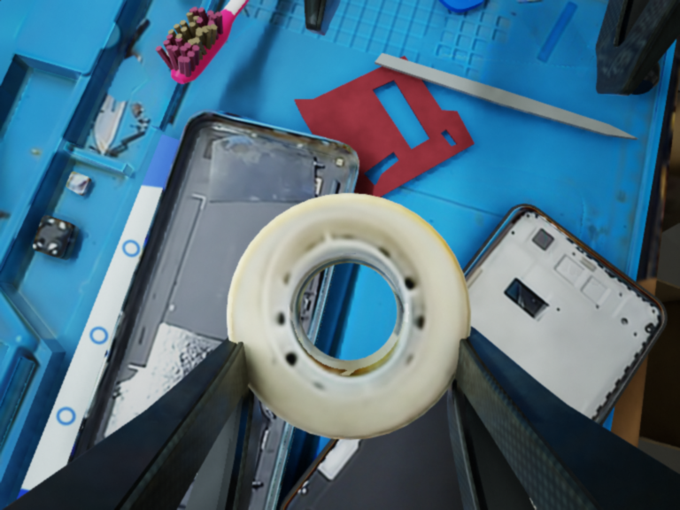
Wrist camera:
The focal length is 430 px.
Depth-wise, which is further back, the white tape roll @ <352, 400> or the tiny silver square block @ <81, 187>?
The tiny silver square block is deeper.
Find the distance between the flat red plate @ <351, 124> and the camera. Report lengths in millimetres.
Roughly 195 mm from the viewpoint.
So how far away from us is the spot at pixel <646, 34> in this picture in millimetres?
102 mm.
